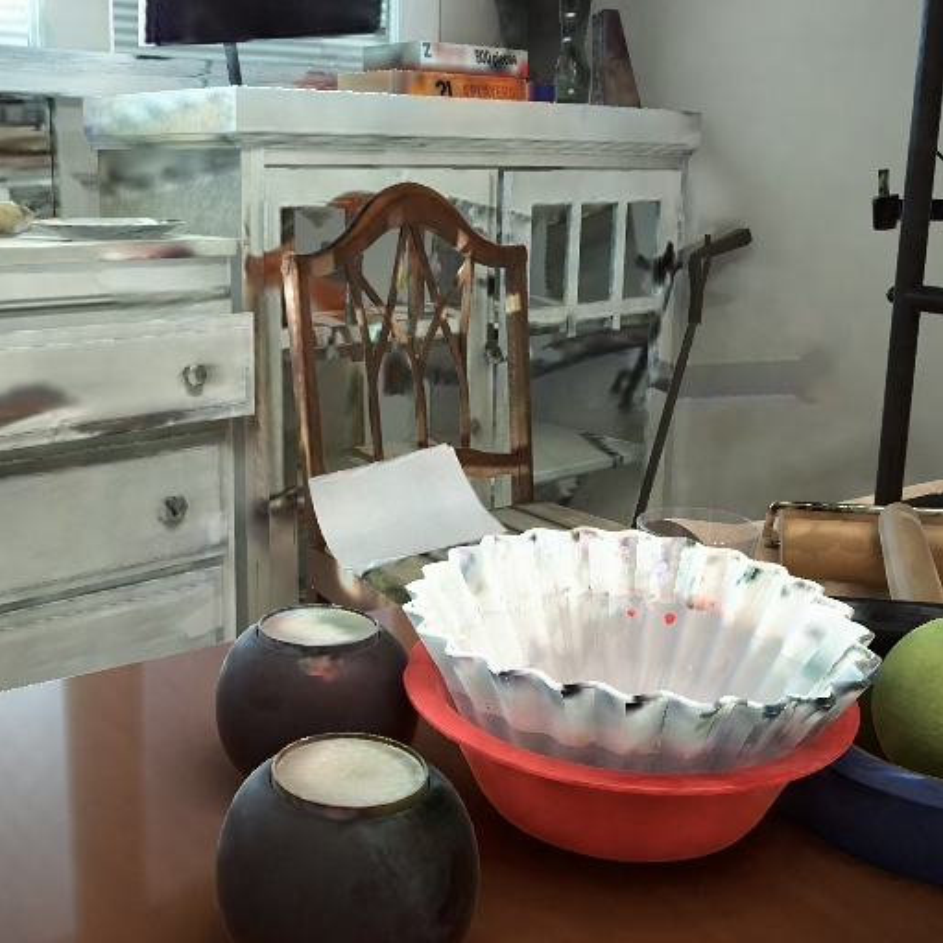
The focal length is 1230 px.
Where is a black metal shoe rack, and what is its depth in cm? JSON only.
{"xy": [931, 298], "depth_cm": 62.4}
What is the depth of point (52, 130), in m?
2.057
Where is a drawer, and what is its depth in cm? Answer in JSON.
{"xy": [56, 390], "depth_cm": 155.9}
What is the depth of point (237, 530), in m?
1.906
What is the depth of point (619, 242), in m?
2.340
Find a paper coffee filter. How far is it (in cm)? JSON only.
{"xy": [537, 604], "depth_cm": 46.6}
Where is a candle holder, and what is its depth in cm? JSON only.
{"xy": [388, 768], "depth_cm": 32.8}
